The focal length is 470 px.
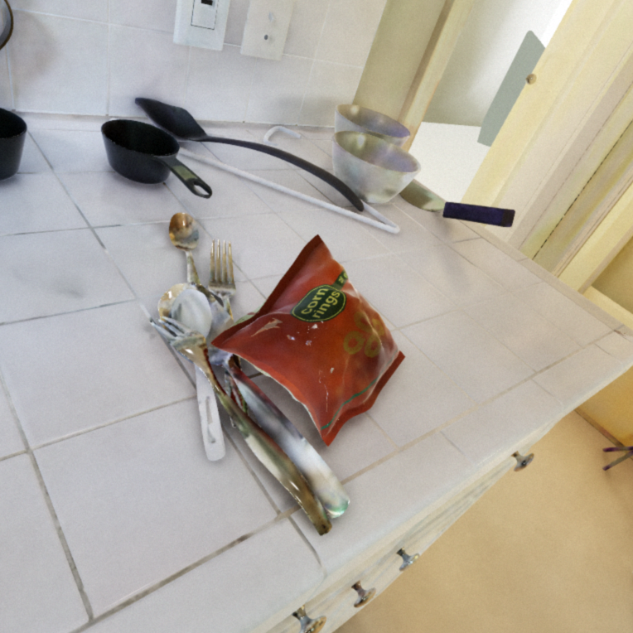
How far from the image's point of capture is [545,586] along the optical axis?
1358mm

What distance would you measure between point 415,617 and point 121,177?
1.212m

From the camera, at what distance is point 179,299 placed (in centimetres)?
37.4

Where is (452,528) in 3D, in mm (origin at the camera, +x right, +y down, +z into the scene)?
(409, 639, 1410)

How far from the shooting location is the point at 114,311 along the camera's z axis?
1.212 ft

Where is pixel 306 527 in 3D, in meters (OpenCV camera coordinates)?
(-0.007, 0.129, 0.280)

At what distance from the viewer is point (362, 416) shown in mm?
367

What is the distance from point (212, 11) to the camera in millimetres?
639

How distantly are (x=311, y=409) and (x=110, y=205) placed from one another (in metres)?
0.318

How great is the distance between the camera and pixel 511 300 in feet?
1.977

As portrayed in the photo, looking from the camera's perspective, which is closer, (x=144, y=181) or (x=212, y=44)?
(x=144, y=181)

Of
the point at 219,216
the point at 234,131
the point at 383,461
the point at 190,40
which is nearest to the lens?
the point at 383,461

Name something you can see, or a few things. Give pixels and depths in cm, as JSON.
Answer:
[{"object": "pie server", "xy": [413, 190], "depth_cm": 79.5}, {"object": "black cooking spoon", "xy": [159, 111], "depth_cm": 66.2}, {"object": "red snack bag", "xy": [335, 376], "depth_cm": 32.3}, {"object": "small bowl", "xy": [352, 152], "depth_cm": 75.4}, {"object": "black measuring cup", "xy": [153, 162], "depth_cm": 51.8}, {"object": "white plastic spoon", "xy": [204, 388], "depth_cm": 32.4}]

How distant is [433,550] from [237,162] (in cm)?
119.2

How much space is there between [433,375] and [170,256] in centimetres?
27.3

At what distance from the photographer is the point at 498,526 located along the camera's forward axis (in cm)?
146.9

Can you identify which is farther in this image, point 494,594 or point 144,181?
point 494,594

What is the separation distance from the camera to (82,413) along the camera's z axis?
0.291 m
